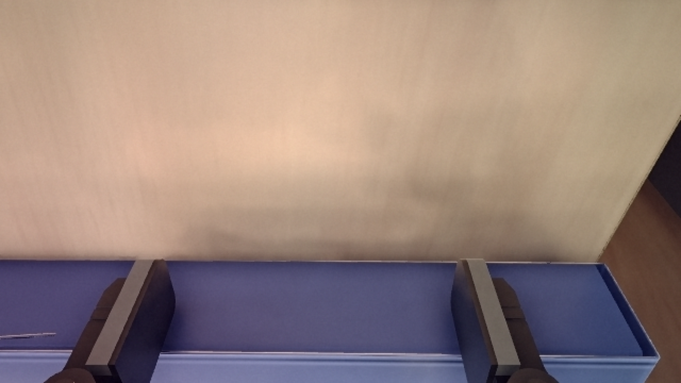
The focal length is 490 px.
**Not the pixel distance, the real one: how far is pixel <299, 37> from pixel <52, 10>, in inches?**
2.3 inches

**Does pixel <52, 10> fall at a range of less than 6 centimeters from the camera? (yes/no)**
no

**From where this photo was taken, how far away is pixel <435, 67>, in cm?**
12.6 centimeters

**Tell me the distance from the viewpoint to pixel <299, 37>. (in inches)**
4.8 inches

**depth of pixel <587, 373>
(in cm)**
14.3 centimeters

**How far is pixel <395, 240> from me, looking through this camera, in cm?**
16.3 centimeters

